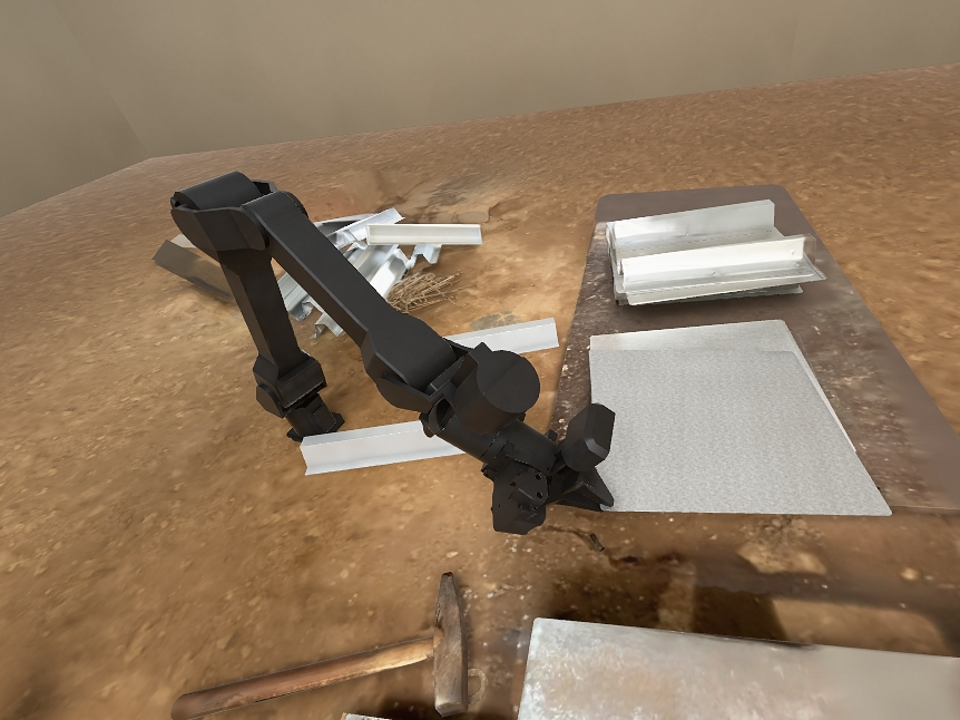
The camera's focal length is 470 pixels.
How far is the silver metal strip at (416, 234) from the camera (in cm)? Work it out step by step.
Actual span ≈ 29.5 cm
Endpoints: (366, 234), (483, 234)
Apparent span = 483 − 366 = 117 px
Depth = focal length × actual span ÷ apparent span = 470 × 29.5 ÷ 117 = 118.5 cm
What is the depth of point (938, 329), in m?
0.76
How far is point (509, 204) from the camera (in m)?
1.46
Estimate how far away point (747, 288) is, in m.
0.75
